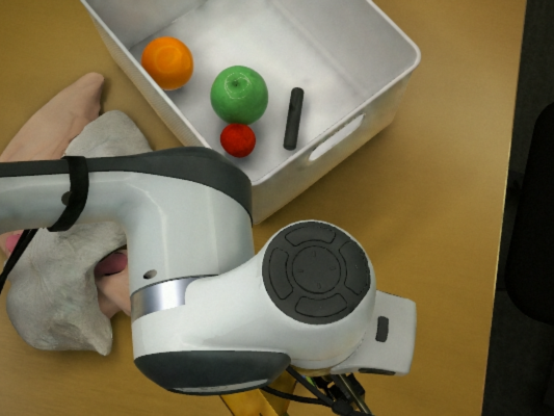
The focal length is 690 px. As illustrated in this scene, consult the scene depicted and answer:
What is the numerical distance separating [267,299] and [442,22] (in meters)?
0.756

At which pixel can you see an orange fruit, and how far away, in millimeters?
[162,62], 962 millimeters

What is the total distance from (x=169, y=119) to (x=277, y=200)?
0.185 meters

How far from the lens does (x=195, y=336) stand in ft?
1.487

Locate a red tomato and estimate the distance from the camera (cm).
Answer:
[232,140], 93.4 cm

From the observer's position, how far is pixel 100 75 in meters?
1.007

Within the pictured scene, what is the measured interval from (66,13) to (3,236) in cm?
37.6

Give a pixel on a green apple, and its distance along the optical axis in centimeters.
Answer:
[242,92], 92.3 centimeters

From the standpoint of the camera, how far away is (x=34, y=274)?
84.0cm

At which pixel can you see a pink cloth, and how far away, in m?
(106, 264), 0.891 m

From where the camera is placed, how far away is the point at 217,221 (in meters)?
0.490

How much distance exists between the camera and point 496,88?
101.0cm

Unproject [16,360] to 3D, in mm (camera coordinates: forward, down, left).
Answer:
(879, 195, 334)

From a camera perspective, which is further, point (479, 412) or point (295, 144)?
point (295, 144)

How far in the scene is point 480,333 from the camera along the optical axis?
2.896 feet

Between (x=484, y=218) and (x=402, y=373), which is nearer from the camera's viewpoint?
(x=402, y=373)

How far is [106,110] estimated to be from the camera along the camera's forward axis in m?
1.007

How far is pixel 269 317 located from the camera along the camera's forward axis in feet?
1.418

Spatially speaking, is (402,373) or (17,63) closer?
(402,373)

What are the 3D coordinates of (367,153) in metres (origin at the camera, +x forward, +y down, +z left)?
(0.976, -0.077, -0.128)

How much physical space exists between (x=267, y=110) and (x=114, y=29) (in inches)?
9.87
